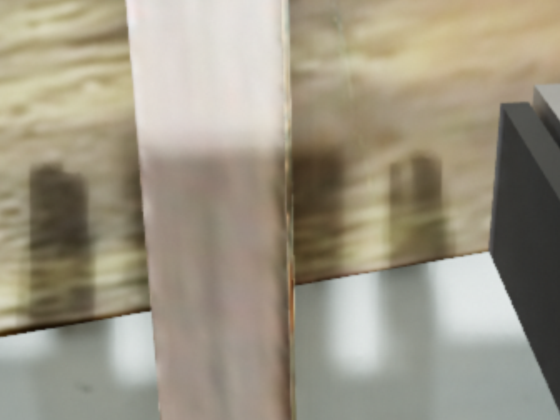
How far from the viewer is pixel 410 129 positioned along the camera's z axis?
157mm

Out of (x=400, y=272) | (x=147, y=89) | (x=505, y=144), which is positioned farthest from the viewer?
(x=400, y=272)

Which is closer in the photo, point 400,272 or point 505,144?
point 505,144

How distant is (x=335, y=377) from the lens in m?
0.200

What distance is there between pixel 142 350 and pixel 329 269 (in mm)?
47

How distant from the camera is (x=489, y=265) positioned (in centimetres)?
19.3

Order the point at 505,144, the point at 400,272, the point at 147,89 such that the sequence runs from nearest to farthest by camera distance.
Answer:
the point at 505,144 → the point at 147,89 → the point at 400,272

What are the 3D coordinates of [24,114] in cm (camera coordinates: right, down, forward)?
(-3.6, -1.3, 15.4)

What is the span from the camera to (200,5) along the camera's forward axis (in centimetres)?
13.8

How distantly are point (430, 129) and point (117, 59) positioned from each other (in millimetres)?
45

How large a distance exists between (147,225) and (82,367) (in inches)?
2.25

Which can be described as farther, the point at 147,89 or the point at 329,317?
the point at 329,317

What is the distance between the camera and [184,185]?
0.481 feet

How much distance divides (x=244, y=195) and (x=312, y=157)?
0.050 feet

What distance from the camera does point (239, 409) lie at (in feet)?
0.525

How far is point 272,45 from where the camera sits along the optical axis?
140 millimetres

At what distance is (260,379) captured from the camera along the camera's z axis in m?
0.158

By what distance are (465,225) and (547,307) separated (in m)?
0.096

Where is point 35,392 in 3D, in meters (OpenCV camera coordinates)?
(-0.044, 0.033, 0.198)

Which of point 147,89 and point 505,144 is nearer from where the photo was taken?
point 505,144

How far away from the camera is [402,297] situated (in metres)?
0.194

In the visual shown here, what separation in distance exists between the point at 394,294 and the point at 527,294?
0.399 feet

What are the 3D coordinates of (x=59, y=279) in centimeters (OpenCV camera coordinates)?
(-3.3, 1.0, 16.3)
